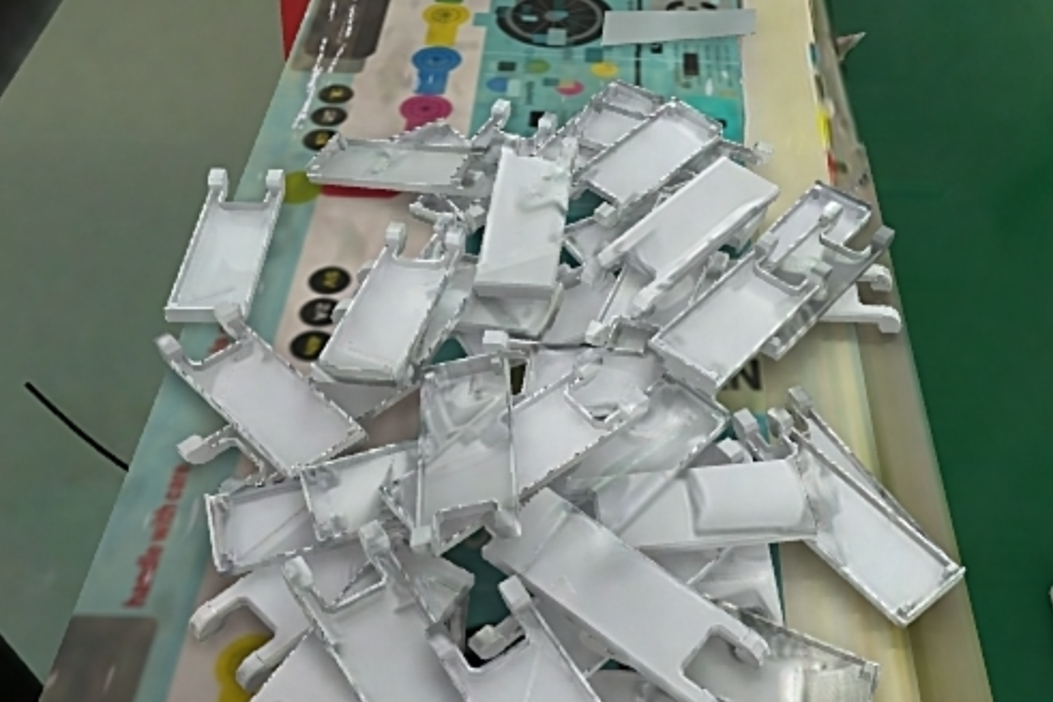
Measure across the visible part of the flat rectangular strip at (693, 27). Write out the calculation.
True size ≈ 10.1 cm
Endpoints: (602, 29), (754, 26)
Apparent size = √((754 − 602)² + (29 − 26)²) = 152 px
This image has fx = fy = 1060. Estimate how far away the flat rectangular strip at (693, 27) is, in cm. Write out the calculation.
Depth = focal length × true size ÷ apparent size = 1060 × 10.1 ÷ 152 = 70.4 cm
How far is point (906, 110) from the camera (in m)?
0.692
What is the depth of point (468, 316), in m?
0.496
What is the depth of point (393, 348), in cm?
46.6
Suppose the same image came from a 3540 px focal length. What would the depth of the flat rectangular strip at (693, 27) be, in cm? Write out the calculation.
Depth = focal length × true size ÷ apparent size = 3540 × 10.1 ÷ 152 = 235.2 cm
